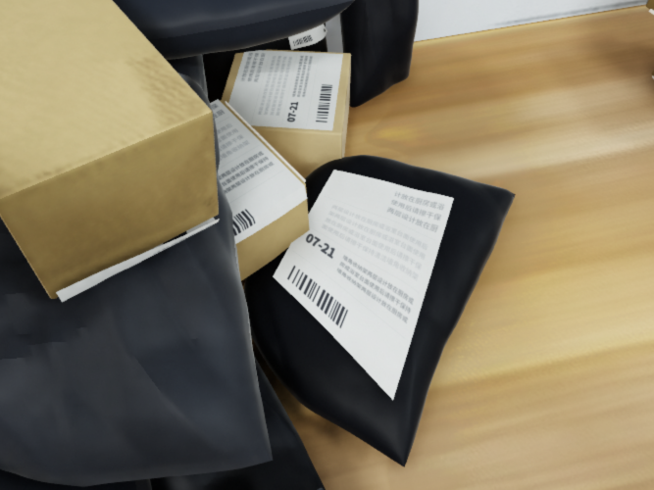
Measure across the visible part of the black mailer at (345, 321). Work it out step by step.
Actual span ≈ 21.0 cm
Edge pixels: (309, 409), (410, 164)
Span in the image = √((410 − 309)² + (409 − 164)²) = 265 px
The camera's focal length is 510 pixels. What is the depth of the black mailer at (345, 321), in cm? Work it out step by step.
Depth = focal length × actual span / span in the image = 510 × 21.0 / 265 = 40.4 cm
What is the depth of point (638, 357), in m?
0.372
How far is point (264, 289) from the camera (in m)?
0.373
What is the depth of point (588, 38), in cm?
57.3
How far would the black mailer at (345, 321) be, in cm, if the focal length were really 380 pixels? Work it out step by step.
Depth = focal length × actual span / span in the image = 380 × 21.0 / 265 = 30.1 cm
